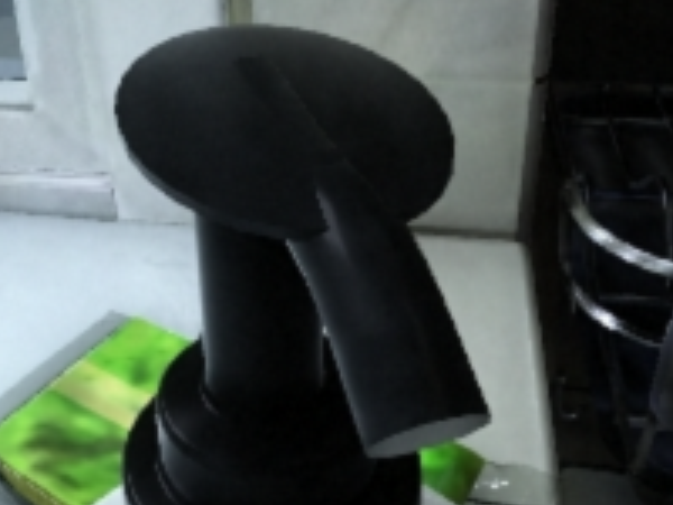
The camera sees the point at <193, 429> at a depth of 79 millimetres.
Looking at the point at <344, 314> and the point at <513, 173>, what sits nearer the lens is the point at <344, 314>.
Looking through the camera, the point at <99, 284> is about 351 millimetres away.
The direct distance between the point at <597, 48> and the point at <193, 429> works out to 544 millimetres.
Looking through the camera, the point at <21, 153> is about 389 millimetres away.
